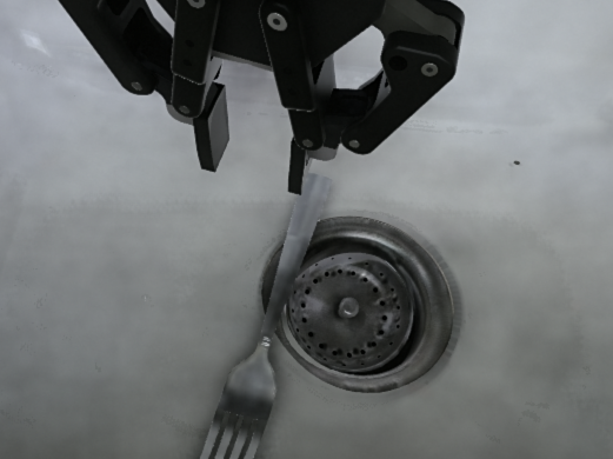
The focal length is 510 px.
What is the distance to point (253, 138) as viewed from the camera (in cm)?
35.0

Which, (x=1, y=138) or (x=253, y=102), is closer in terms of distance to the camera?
(x=1, y=138)

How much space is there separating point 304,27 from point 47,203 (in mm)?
217

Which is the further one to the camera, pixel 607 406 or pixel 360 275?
pixel 360 275

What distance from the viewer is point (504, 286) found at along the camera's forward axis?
30.7 cm

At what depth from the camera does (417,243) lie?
31.8cm

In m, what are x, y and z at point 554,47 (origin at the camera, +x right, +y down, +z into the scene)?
(0.180, -0.131, 0.358)

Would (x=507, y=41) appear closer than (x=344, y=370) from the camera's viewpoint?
No

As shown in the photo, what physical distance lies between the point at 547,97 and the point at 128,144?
11.98 inches

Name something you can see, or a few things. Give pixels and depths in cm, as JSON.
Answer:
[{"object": "fork", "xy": [248, 378], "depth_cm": 26.2}]

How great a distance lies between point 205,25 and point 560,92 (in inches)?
12.48

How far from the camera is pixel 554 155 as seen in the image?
368 millimetres

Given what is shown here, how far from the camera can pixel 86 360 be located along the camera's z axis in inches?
10.40

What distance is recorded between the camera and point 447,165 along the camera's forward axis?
0.354 meters

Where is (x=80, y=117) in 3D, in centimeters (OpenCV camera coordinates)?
(-14.5, -7.3, 34.5)

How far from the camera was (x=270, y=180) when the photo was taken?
1.093ft

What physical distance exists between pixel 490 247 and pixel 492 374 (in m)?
0.083

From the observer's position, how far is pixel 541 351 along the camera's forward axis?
0.287 m
